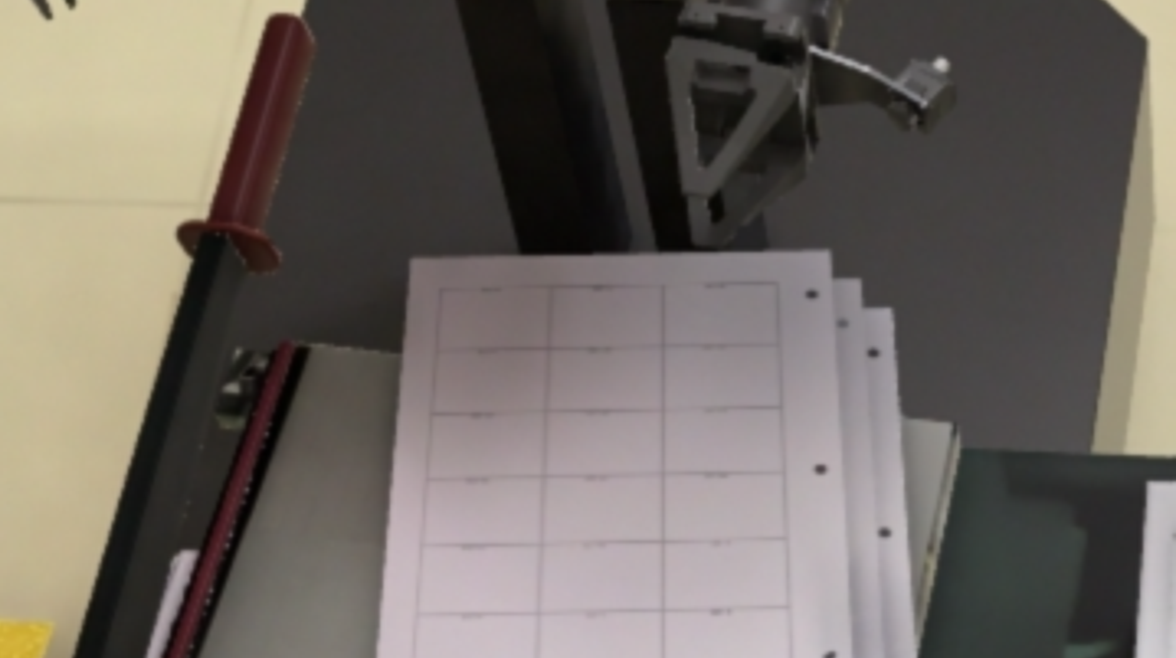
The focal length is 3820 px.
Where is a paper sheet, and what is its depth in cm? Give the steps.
Pixel: (646, 509)
Opposite edges: (390, 489), (841, 481)
Span in the image = sqrt((841 - 390)^2 + (489 - 481)^2) = 451 px
Real span ≈ 22.0 cm
Distance from the camera = focal length * real span / span in the image = 3820 * 22.0 / 451 = 186.3 cm
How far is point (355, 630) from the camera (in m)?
1.847
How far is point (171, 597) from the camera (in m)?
1.913
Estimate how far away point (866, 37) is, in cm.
267.0
